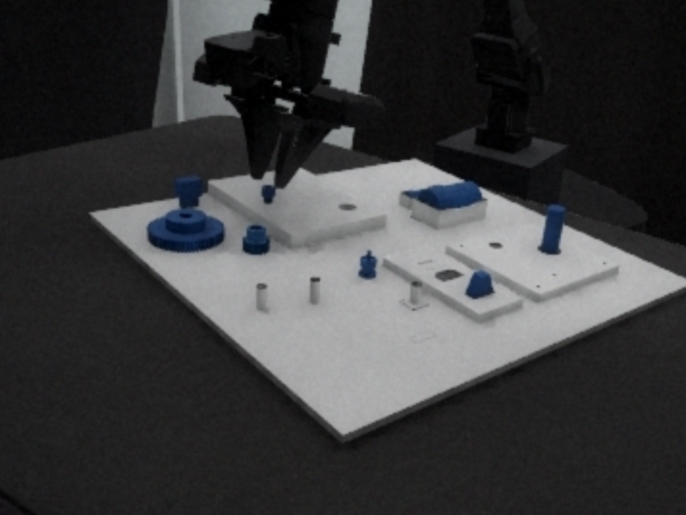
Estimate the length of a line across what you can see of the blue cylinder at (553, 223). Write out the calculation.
Real size: about 4.4 cm
Edge pixels: (549, 252), (557, 204)
Size in pixels = sqrt((557 - 549)^2 + (252 - 204)^2) = 49 px
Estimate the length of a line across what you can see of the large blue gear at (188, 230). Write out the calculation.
Real size: about 6.3 cm
Edge pixels: (146, 230), (225, 230)
Size in pixels = 225 - 146 = 79 px
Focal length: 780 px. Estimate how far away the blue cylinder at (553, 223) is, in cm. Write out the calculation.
Distance from the camera = focal length * real size / size in pixels = 780 * 4.4 / 49 = 70.0 cm
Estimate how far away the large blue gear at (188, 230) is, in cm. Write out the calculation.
Distance from the camera = focal length * real size / size in pixels = 780 * 6.3 / 79 = 62.2 cm
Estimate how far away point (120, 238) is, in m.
0.653
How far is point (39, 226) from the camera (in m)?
0.675
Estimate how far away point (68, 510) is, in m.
0.384
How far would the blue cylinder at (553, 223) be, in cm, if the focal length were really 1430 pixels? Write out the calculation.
Distance from the camera = focal length * real size / size in pixels = 1430 * 4.4 / 49 = 128.4 cm
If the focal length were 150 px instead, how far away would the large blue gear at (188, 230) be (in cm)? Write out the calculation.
Distance from the camera = focal length * real size / size in pixels = 150 * 6.3 / 79 = 12.0 cm
